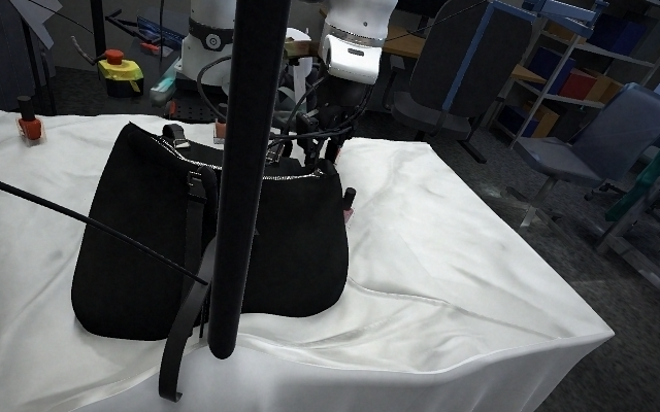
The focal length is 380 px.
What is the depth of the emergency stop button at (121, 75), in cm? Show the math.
Actual size ≈ 11.3 cm
Edge pixels: (121, 51), (121, 97)
Size in the image = 97 − 51 = 46 px
Depth = focal length × actual size / size in the image = 380 × 11.3 / 46 = 93.3 cm
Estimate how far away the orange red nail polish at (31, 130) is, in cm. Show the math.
Actual size ≈ 4.1 cm
Edge pixels: (29, 120), (35, 145)
Size in the image = √((35 − 29)² + (145 − 120)²) = 26 px
Depth = focal length × actual size / size in the image = 380 × 4.1 / 26 = 59.9 cm
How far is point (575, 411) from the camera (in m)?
1.42
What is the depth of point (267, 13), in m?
0.19
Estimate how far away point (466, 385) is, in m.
0.52
